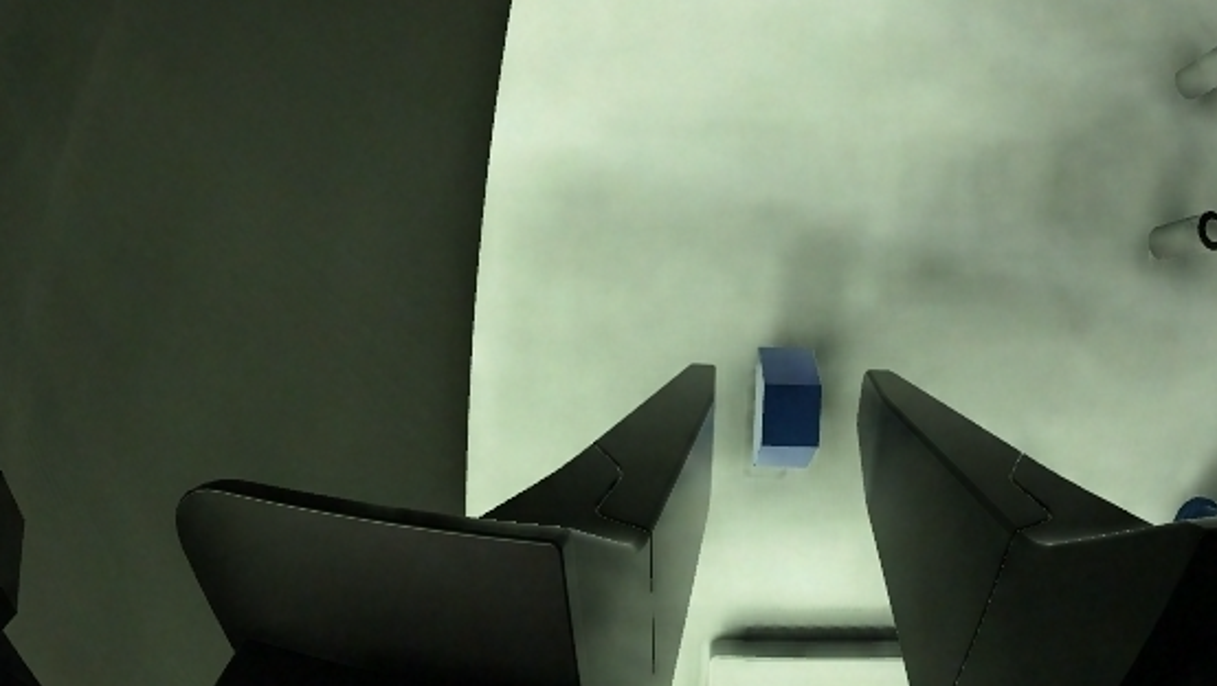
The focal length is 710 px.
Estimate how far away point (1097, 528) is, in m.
0.056
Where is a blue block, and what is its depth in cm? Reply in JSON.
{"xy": [800, 405], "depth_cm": 10.6}
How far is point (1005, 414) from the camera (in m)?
0.130
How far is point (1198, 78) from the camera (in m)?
0.126
